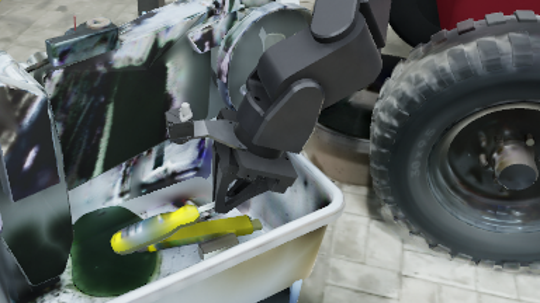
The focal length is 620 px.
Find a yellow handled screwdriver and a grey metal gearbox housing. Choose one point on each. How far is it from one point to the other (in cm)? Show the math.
Yellow handled screwdriver: pixel (159, 230), depth: about 69.1 cm
Grey metal gearbox housing: pixel (75, 117), depth: about 66.4 cm
Gap in the image plane: about 15.4 cm
Depth gap = 69.1 - 66.4 = 2.7 cm
Straight-line distance = sqrt(gap in the image plane^2 + depth gap^2) = sqrt(15.4^2 + 2.7^2) = 15.6 cm
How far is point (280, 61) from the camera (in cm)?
60.2
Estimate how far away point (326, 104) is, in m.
0.61
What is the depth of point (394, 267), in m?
1.83
